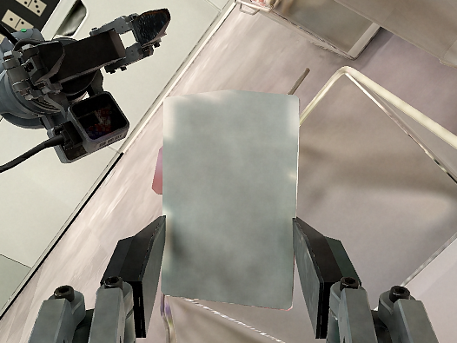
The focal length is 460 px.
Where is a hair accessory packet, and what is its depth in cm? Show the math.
Position in the image: (206, 178)
Endpoints: (219, 302), (228, 89)
Size in pixels = √((228 - 219)² + (302 - 89)²) = 213 px
Actual size ≈ 8.9 cm
Distance from the camera = focal length · actual size / size in pixels = 460 · 8.9 / 213 = 19.2 cm
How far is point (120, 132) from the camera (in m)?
0.41
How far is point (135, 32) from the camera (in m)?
0.36
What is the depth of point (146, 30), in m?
0.35
